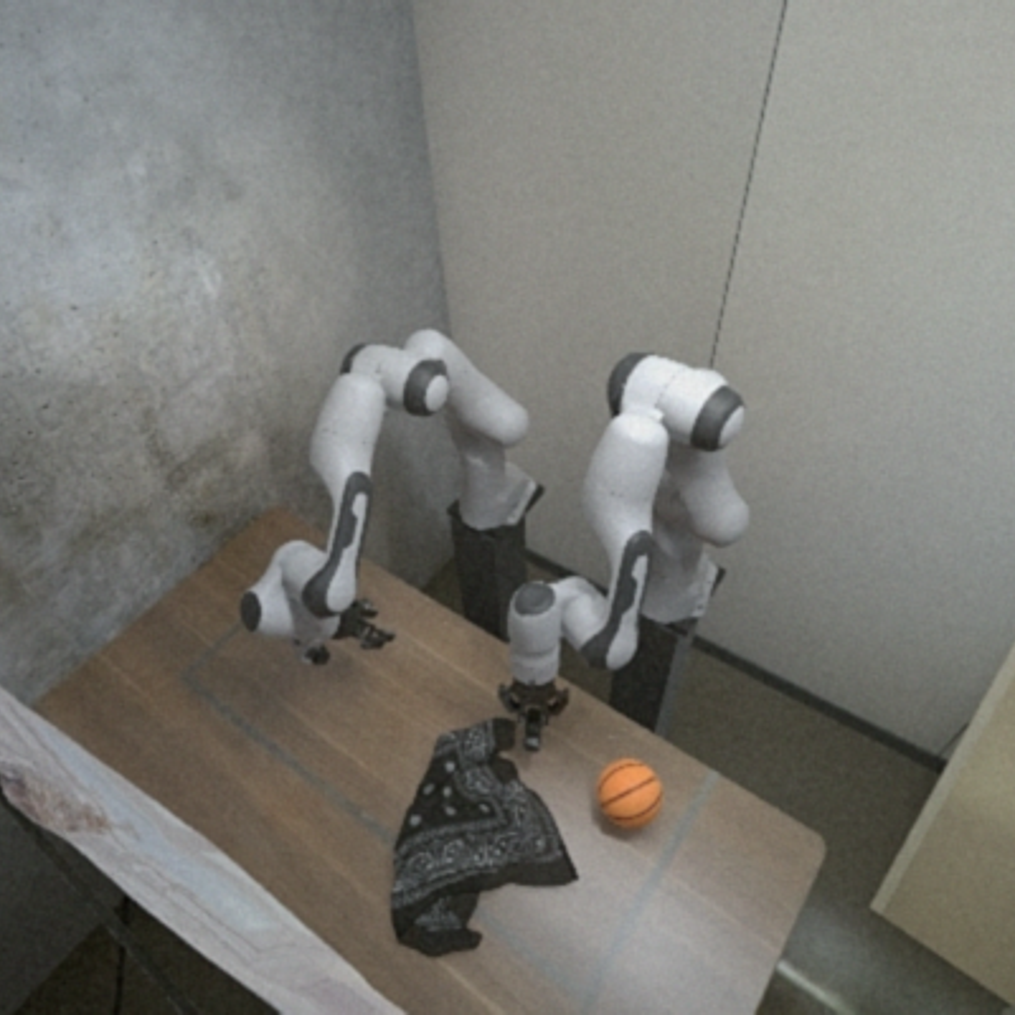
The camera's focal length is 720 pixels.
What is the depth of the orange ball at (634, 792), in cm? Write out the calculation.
Actual span ≈ 11.4 cm
Opposite edges: (596, 792), (662, 792)
Span in the image = 662 − 596 = 66 px
Depth = focal length × actual span ÷ span in the image = 720 × 11.4 ÷ 66 = 124.4 cm
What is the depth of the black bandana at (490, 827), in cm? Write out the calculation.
Actual span ≈ 29.8 cm
Opposite edges: (393, 867), (545, 805)
Span in the image = √((545 − 393)² + (867 − 805)²) = 164 px
Depth = focal length × actual span ÷ span in the image = 720 × 29.8 ÷ 164 = 130.8 cm
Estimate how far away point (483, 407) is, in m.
1.52
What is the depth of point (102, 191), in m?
1.28
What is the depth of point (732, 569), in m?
2.19
